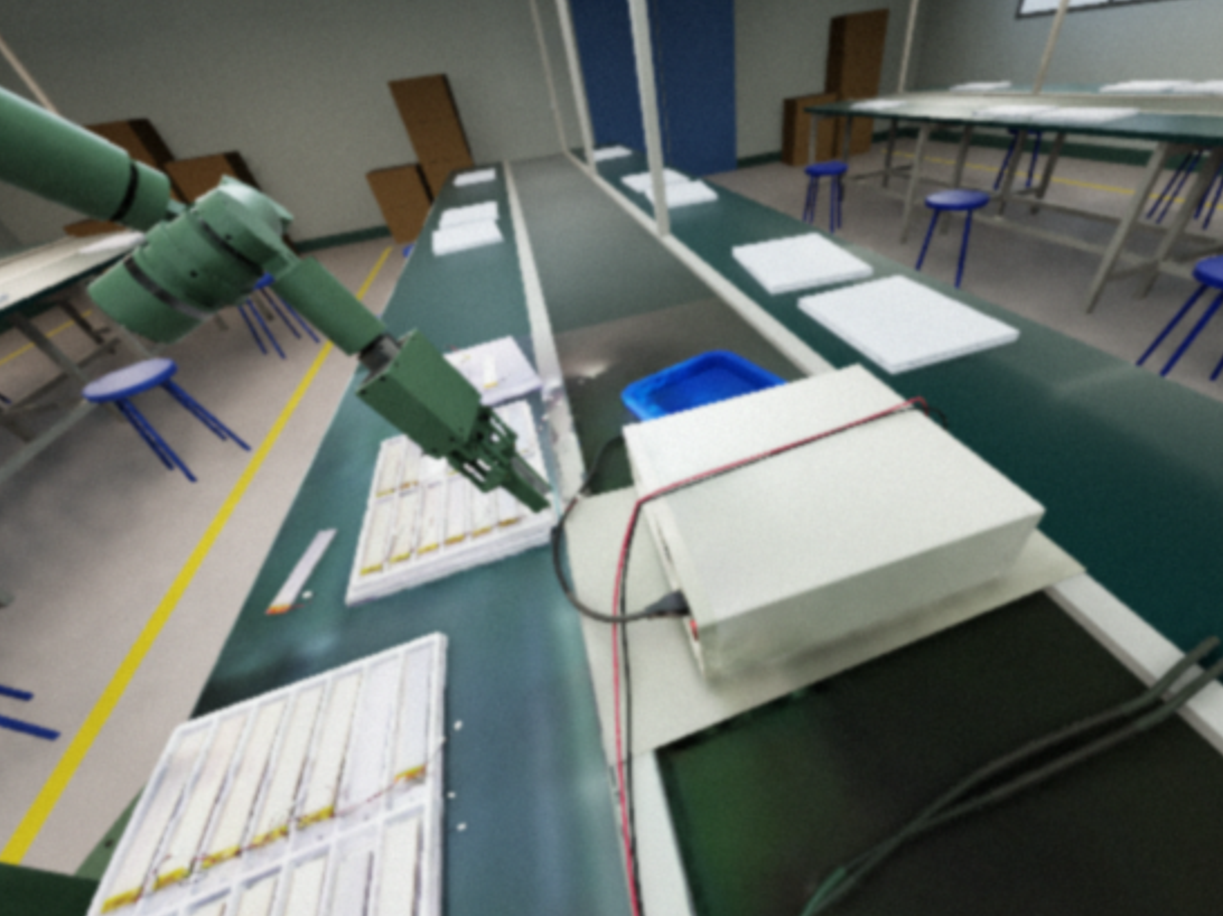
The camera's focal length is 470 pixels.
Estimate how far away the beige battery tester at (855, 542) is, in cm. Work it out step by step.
Real span ≈ 18.6 cm
Edges: (818, 439), (882, 617)
Apparent span = √((882 − 818)² + (617 − 439)²) = 189 px
Distance from the camera = focal length × real span / apparent span = 470 × 18.6 / 189 = 46.3 cm
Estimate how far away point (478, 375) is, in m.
0.928
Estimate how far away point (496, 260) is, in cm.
154.7
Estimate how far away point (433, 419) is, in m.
0.439
